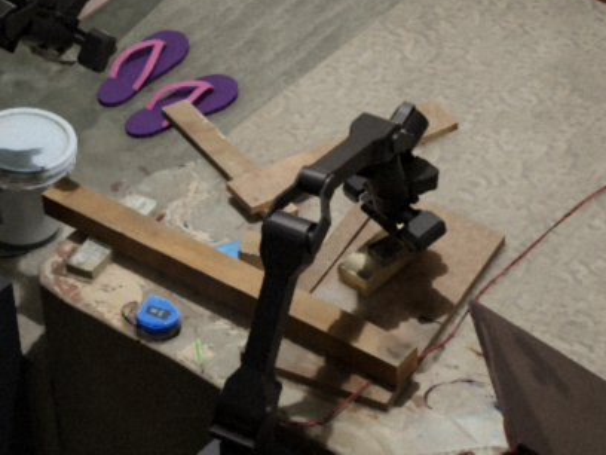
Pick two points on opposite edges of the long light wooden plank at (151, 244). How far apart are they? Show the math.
Real span ≈ 6.8 cm
Edges: (144, 261), (162, 223)
Span in pixels = √((162 − 144)² + (261 − 223)²) = 42 px
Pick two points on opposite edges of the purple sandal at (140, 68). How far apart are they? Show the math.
Real span ≈ 7.7 cm
Edges: (127, 49), (151, 82)
Span in pixels = √((151 − 127)² + (82 − 49)²) = 41 px
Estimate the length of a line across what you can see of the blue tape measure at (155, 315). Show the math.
Real span ≈ 6.5 cm
Edges: (139, 331), (169, 302)
Span in pixels = √((169 − 139)² + (331 − 302)²) = 42 px
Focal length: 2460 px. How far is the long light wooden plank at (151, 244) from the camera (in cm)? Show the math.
Depth = focal length × real span / span in pixels = 2460 × 6.8 / 42 = 398.3 cm
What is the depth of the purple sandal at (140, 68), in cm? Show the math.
Depth = focal length × real span / span in pixels = 2460 × 7.7 / 41 = 462.0 cm
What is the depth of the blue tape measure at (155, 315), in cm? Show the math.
Depth = focal length × real span / span in pixels = 2460 × 6.5 / 42 = 380.7 cm
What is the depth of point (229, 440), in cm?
354.6
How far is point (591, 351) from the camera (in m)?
3.795
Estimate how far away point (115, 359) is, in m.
3.890
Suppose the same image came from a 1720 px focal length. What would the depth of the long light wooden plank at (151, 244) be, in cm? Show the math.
Depth = focal length × real span / span in pixels = 1720 × 6.8 / 42 = 278.5 cm
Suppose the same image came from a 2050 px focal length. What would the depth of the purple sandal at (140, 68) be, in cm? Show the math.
Depth = focal length × real span / span in pixels = 2050 × 7.7 / 41 = 385.0 cm
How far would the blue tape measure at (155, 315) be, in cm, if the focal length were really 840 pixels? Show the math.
Depth = focal length × real span / span in pixels = 840 × 6.5 / 42 = 130.0 cm
